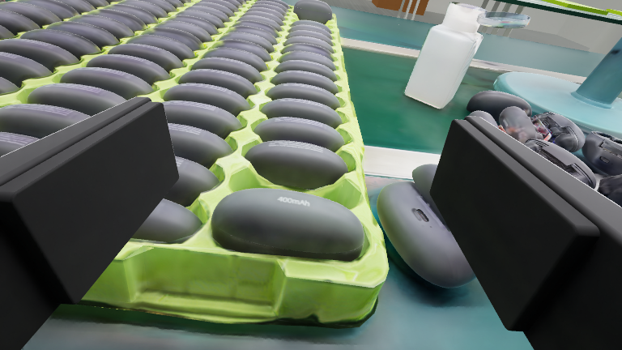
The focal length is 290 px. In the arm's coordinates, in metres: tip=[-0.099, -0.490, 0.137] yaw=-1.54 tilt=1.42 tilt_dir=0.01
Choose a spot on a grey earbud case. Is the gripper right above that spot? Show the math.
Grey earbud case: pixel (292, 219)
Spot straight below the gripper: (284, 272)
Offset right in the image ≈ 0.000 m
Offset up in the image ≈ 0.014 m
Image right, in the arm's axes = (cos(yaw), sin(yaw)) = (cos(-1.54), sin(-1.54)) = (0.031, -1.000)
Image up, in the arm's axes = (-sin(yaw), cos(yaw)) = (1.000, 0.031)
Move = offset right · image right + offset up · image up = 0.000 · (0.031, -1.000) + 0.014 · (1.000, 0.031) = (0.014, 0.000) m
New position = tip + move = (-0.099, -0.490) + (0.014, 0.000) = (-0.085, -0.490) m
Distance to move = √(0.014² + 0.000²) = 0.014 m
Lined up (within 0.02 m)? 0.014 < 0.02, so yes
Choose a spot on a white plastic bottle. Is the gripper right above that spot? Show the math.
White plastic bottle: pixel (459, 23)
Spot straight below the gripper: (284, 272)
Offset right in the image ≈ 0.151 m
Offset up in the image ≈ 0.276 m
Image right, in the arm's axes = (cos(yaw), sin(yaw)) = (cos(-1.54), sin(-1.54)) = (0.031, -1.000)
Image up, in the arm's axes = (-sin(yaw), cos(yaw)) = (1.000, 0.031)
Move = offset right · image right + offset up · image up = 0.151 · (0.031, -1.000) + 0.276 · (1.000, 0.031) = (0.281, -0.142) m
New position = tip + move = (-0.099, -0.490) + (0.281, -0.142) = (0.182, -0.632) m
Distance to move = √(0.281² + (-0.142)²) = 0.315 m
Lined up (within 0.02 m)? 0.315 ≥ 0.02, so no
